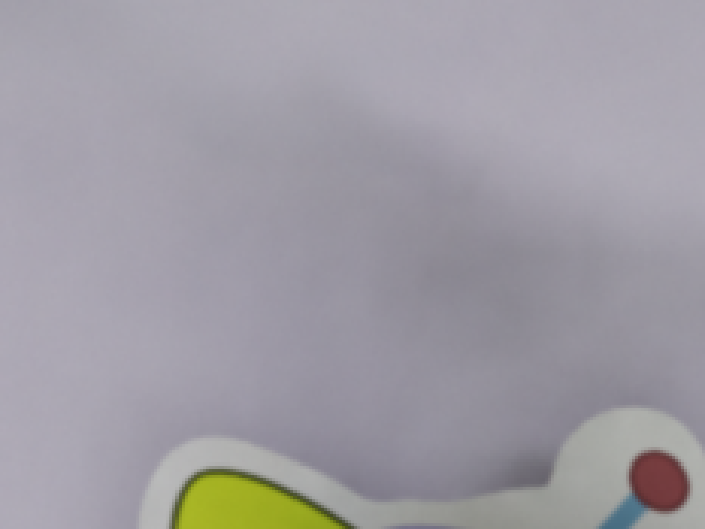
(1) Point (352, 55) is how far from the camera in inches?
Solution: Approximately 6.7 in
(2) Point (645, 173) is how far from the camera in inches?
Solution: Approximately 6.3 in
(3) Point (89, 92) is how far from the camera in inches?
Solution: Approximately 6.8 in
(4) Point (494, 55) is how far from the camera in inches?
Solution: Approximately 6.6 in
